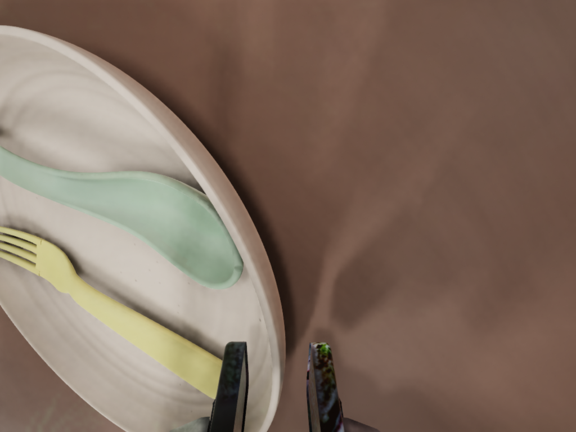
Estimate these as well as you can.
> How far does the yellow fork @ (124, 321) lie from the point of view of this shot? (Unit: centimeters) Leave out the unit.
17.2
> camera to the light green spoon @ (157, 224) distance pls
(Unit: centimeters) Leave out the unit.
14.0
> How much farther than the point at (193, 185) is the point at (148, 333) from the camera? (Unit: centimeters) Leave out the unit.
3.8
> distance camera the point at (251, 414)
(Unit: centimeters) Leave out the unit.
15.0
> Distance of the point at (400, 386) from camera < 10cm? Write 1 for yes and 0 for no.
0
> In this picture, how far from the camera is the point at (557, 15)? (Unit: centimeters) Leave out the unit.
7.2
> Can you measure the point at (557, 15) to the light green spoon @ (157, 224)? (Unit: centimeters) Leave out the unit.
13.4
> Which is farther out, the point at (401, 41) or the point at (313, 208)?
point at (313, 208)
